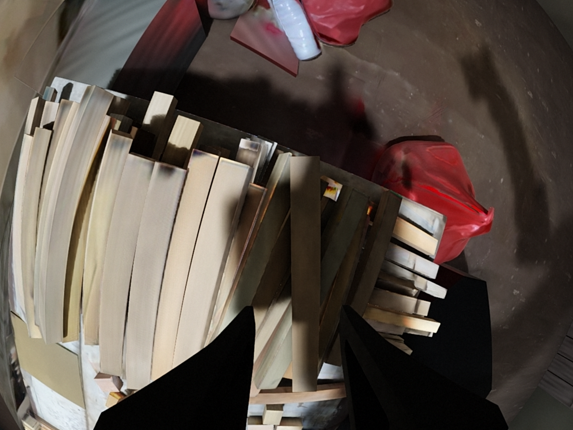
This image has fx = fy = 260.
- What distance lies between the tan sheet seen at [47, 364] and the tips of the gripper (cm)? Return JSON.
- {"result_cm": 40.5}
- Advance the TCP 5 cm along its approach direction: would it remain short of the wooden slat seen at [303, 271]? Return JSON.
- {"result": false}
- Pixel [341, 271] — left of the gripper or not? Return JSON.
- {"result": false}
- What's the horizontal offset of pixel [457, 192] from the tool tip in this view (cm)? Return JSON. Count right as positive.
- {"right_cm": 29.3}
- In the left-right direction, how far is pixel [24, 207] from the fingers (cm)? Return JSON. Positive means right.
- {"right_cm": -16.2}
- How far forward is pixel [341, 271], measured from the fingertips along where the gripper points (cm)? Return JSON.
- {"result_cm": 7.9}
